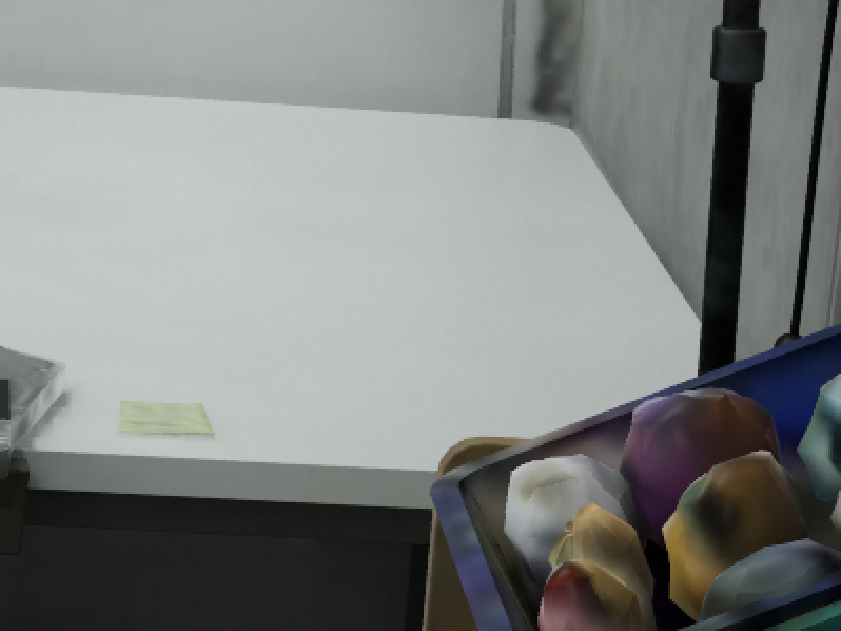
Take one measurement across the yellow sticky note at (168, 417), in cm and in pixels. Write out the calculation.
True size ≈ 6.2 cm
Endpoints: (120, 416), (208, 419)
Size in the image = sqrt((208 - 120)^2 + (419 - 416)^2) = 88 px
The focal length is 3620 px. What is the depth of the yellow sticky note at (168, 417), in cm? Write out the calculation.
Depth = focal length * true size / size in the image = 3620 * 6.2 / 88 = 255.0 cm
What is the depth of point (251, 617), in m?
3.76
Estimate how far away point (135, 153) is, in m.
3.35
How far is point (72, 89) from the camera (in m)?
3.60
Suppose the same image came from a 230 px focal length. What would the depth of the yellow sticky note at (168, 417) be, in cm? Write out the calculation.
Depth = focal length * true size / size in the image = 230 * 6.2 / 88 = 16.2 cm
